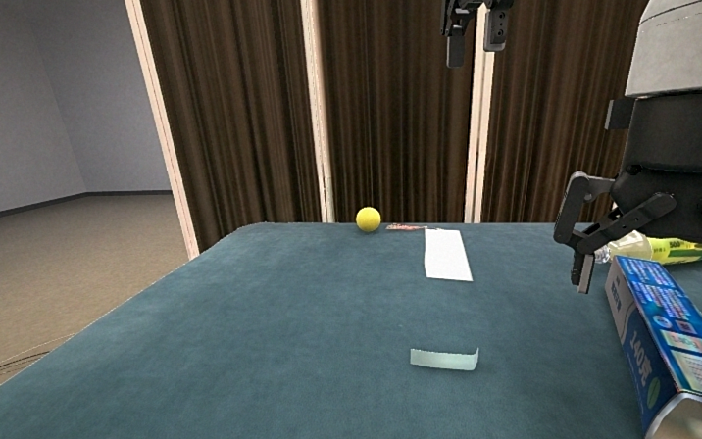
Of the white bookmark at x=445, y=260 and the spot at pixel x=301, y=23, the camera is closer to the white bookmark at x=445, y=260.
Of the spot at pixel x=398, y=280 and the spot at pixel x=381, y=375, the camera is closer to the spot at pixel x=381, y=375.
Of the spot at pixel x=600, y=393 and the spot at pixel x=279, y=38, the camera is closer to the spot at pixel x=600, y=393.
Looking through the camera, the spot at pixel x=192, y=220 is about 39.6 inches away.
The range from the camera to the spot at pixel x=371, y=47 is 40.2 inches.
